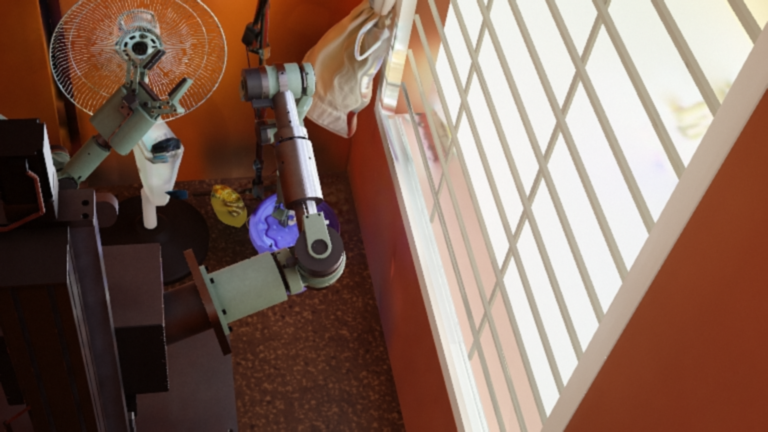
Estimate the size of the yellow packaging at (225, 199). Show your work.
Real size ≈ 12.7 cm
Edges: (219, 185), (237, 226)
Size in pixels = √((237 - 219)² + (226 - 185)²) = 45 px
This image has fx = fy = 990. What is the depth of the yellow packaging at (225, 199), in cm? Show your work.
Depth = focal length × real size / size in pixels = 990 × 12.7 / 45 = 279.4 cm
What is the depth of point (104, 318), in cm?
133.8
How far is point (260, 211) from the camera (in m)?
2.56
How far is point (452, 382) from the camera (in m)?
2.02
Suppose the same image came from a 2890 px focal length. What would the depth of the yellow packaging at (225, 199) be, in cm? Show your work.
Depth = focal length × real size / size in pixels = 2890 × 12.7 / 45 = 815.6 cm
